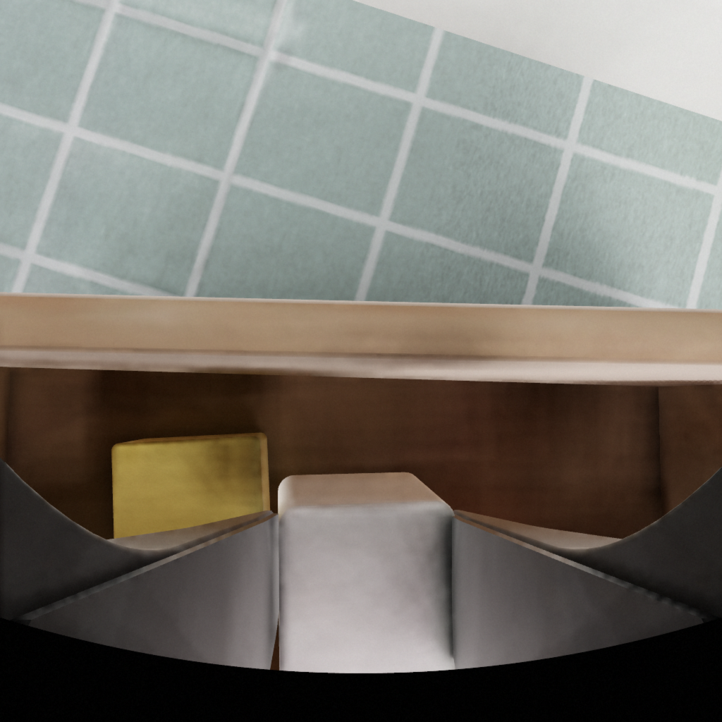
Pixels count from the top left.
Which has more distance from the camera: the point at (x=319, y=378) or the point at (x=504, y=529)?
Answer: The point at (x=319, y=378) is further away.
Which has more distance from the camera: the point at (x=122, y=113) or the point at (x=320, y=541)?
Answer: The point at (x=122, y=113) is further away.
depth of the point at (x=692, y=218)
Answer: 232 mm.
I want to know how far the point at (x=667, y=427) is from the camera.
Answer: 215 mm from the camera.
